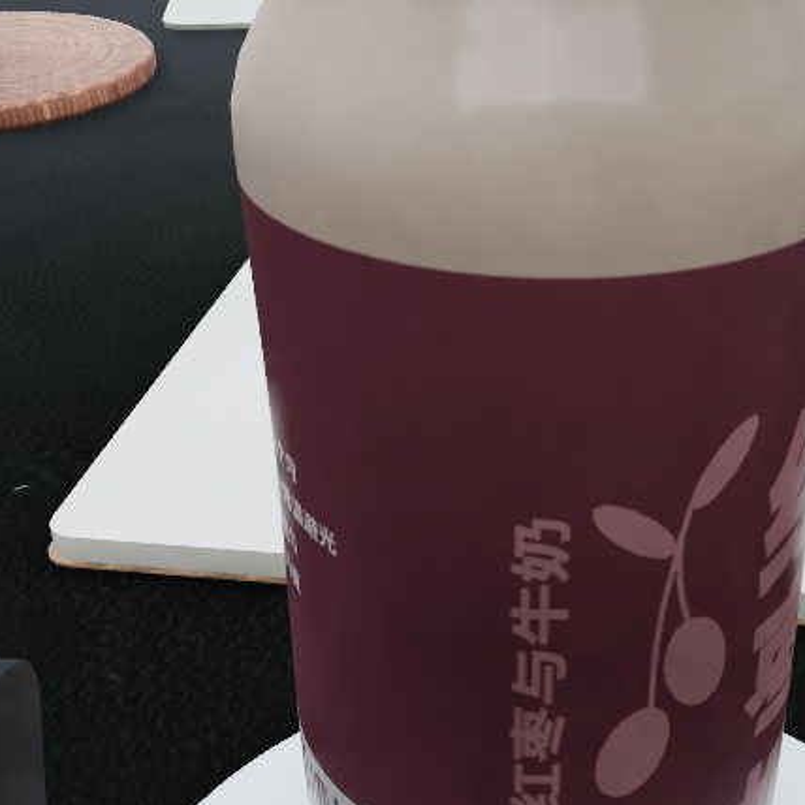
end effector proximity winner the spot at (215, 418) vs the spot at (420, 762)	The spot at (420, 762).
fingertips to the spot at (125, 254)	32.0 centimeters.
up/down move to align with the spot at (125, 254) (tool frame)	Up: 3.6 centimeters.
